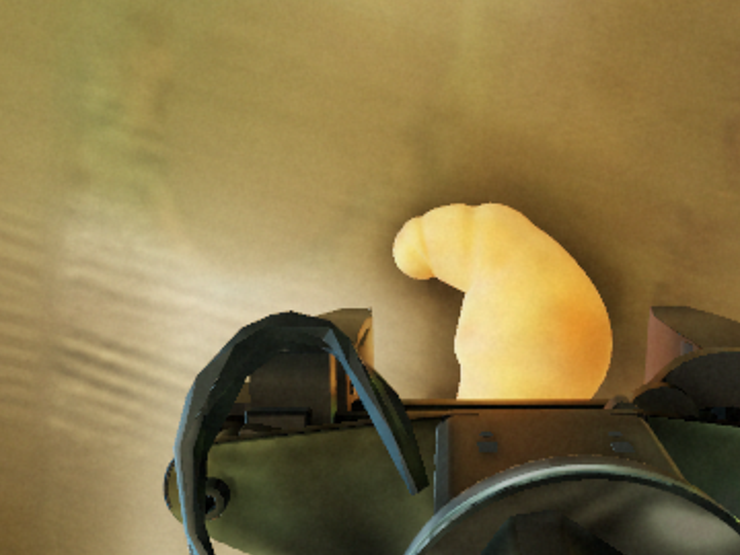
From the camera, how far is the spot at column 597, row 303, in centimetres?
21.1 centimetres

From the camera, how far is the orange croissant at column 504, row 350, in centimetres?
20.7 centimetres

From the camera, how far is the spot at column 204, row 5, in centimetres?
22.6 centimetres

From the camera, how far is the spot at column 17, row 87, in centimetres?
23.2 centimetres

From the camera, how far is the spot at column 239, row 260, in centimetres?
23.4 centimetres

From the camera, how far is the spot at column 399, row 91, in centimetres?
22.5 centimetres

